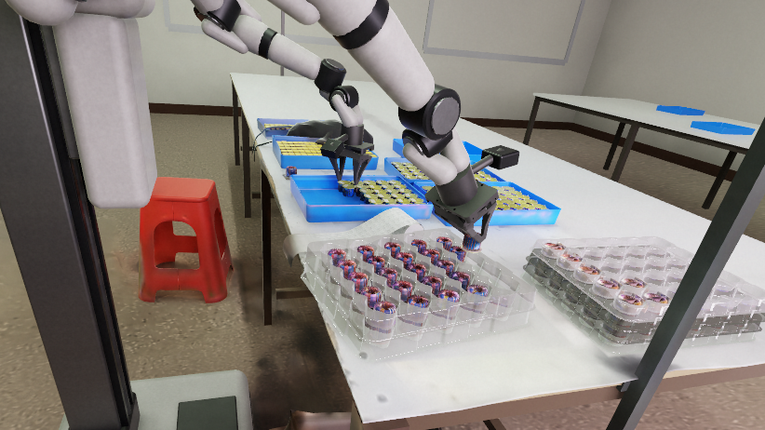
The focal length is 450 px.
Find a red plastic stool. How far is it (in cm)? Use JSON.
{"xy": [182, 203], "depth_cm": 180.6}
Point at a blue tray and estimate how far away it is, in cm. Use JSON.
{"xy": [544, 217], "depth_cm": 110.6}
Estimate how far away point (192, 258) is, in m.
2.33
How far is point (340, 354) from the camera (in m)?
0.61
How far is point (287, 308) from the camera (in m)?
2.00
